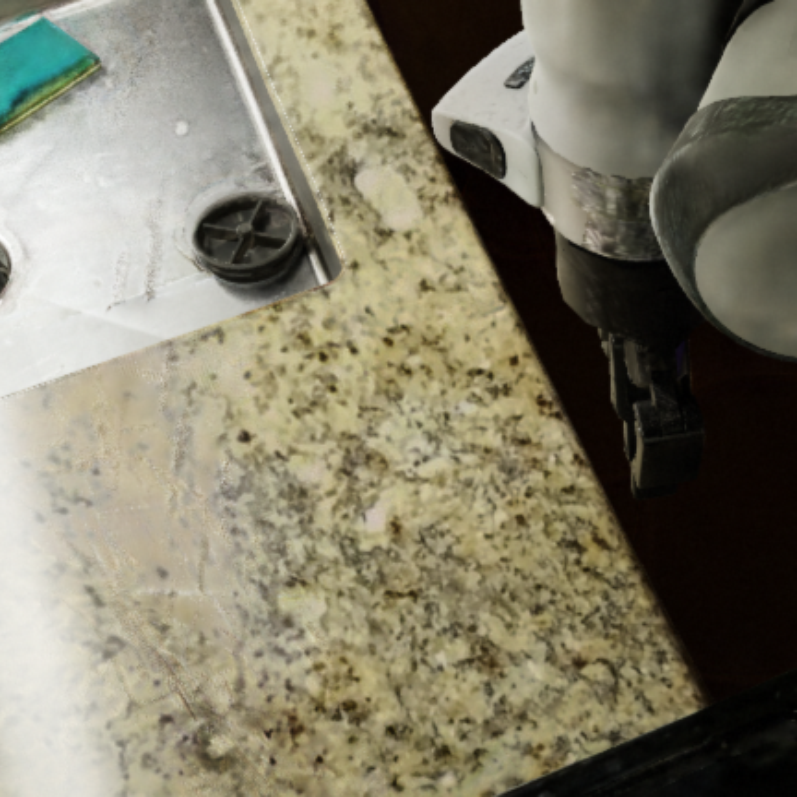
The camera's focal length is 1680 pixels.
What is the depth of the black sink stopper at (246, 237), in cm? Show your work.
Physical span ≈ 8.3 cm
Edge pixels: (191, 237), (298, 237)
Span in the image = 298 - 191 = 107 px
Distance from the camera = focal length * physical span / span in the image = 1680 * 8.3 / 107 = 130.3 cm
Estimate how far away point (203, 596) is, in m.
0.973
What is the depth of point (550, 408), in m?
1.035
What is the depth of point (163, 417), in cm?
104.5
